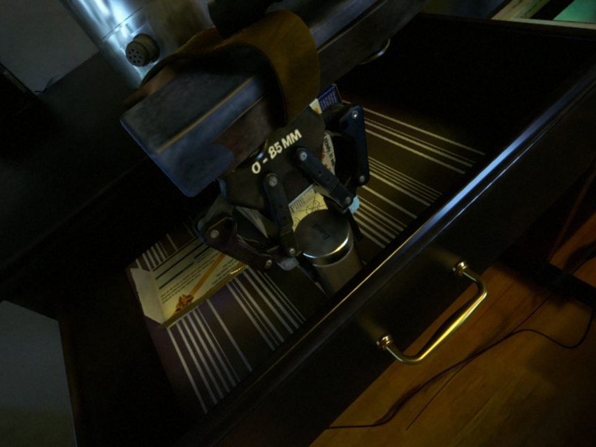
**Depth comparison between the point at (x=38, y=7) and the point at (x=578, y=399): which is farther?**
The point at (x=578, y=399), by depth.

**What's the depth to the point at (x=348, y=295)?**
About 21.6 centimeters from the camera.

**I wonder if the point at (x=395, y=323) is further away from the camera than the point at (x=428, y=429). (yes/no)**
no

